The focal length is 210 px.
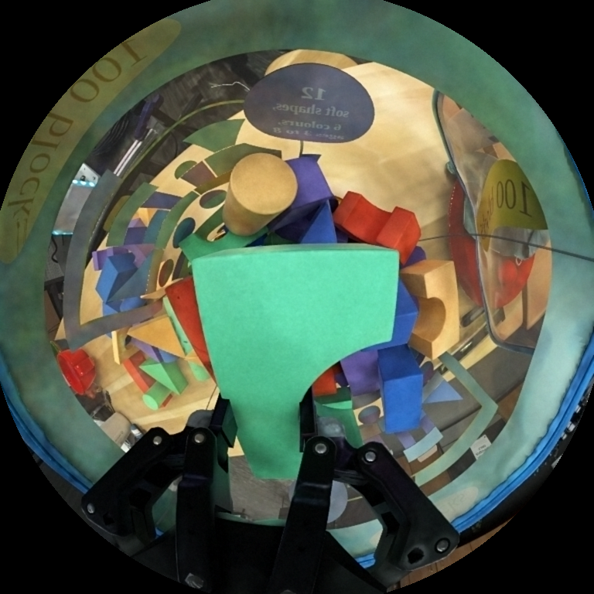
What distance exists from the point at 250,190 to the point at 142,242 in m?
0.09

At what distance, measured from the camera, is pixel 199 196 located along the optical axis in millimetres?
142

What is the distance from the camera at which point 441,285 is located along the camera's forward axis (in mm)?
138

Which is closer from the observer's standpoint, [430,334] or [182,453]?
[182,453]

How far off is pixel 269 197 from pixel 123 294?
0.384 feet

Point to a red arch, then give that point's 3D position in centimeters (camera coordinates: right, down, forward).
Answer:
(366, 227), at (6.6, -6.5, 18.7)

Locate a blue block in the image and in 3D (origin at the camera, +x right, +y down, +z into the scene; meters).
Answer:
[404,375], at (0.090, 0.066, 0.156)

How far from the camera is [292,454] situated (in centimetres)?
10.2

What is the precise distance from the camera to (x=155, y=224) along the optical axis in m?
0.12

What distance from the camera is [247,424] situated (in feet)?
0.30

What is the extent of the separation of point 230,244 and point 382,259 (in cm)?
14.1

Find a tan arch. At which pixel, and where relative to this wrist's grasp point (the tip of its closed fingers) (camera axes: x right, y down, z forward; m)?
[422, 278], offset (0.106, -0.060, 0.025)

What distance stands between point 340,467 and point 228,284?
79 mm

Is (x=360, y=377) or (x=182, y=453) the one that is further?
(x=360, y=377)

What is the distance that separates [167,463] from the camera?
0.192 feet

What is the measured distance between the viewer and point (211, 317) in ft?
0.24

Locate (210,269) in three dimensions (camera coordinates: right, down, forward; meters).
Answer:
(-0.030, -0.009, 0.069)

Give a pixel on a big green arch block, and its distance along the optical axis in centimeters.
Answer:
(280, 341), 7.7 centimeters

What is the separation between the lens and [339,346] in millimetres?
79

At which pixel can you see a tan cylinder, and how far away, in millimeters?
(254,198), 102 millimeters

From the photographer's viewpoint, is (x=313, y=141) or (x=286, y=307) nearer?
(x=286, y=307)

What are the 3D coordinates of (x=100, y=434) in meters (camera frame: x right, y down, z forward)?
(-0.107, 0.075, 0.062)
